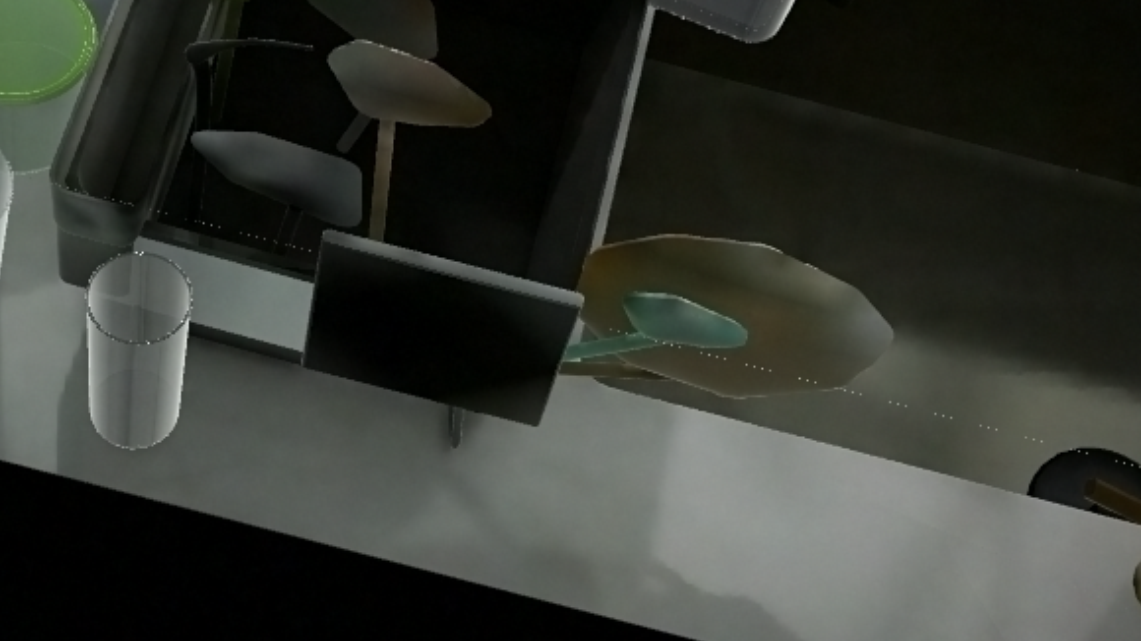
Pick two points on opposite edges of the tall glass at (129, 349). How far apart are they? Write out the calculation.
Real size ≈ 4.9 cm
Edge pixels: (88, 349), (184, 349)
Size in the image = 184 - 88 = 96 px
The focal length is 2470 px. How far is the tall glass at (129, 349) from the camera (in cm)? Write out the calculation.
Depth = focal length * real size / size in the image = 2470 * 4.9 / 96 = 126.1 cm
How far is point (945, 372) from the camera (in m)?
1.737
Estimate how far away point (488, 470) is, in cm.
136.1
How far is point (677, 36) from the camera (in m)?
1.807
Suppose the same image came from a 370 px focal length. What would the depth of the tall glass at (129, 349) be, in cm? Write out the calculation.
Depth = focal length * real size / size in the image = 370 * 4.9 / 96 = 18.9 cm
